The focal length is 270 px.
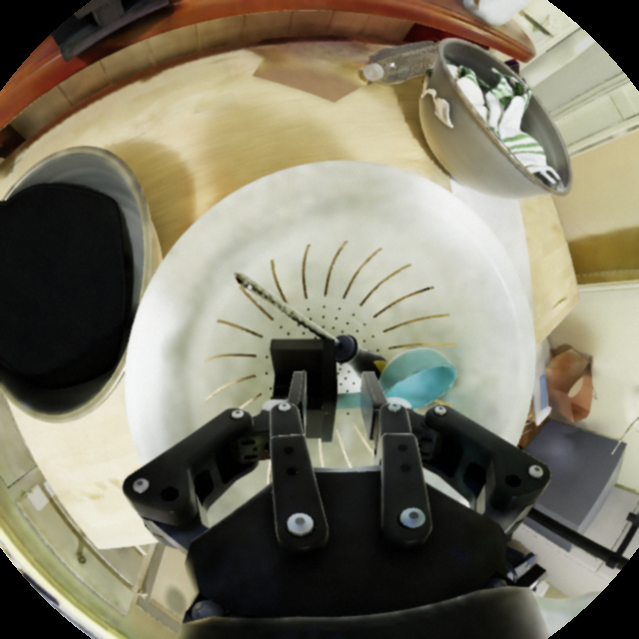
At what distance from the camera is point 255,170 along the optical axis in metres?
0.27

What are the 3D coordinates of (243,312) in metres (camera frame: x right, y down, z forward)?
(-0.063, -0.006, 0.217)

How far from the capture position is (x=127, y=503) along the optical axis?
0.23 meters

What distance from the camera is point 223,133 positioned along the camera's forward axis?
25.5cm

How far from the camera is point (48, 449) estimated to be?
199 mm

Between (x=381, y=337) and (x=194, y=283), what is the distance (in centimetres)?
20.8

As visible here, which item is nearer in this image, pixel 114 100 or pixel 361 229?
pixel 361 229

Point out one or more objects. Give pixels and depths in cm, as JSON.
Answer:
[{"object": "paper bag", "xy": [573, 387], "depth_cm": 105.4}, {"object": "screwdriver", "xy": [374, 360], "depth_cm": 22.6}, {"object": "flat brown sheet", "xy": [319, 57], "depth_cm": 27.9}]

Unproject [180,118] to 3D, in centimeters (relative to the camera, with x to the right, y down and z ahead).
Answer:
(-17.5, -25.2, 24.1)

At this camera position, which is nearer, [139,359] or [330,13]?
[139,359]

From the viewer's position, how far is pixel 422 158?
0.32 m

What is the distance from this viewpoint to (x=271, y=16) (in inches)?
9.62

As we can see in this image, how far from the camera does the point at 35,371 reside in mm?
139

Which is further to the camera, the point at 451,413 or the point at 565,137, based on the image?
the point at 565,137

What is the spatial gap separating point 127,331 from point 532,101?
25.58 inches

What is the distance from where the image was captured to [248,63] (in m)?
0.26

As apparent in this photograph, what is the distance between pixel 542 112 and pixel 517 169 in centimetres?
22.7

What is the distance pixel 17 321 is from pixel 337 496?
0.28m
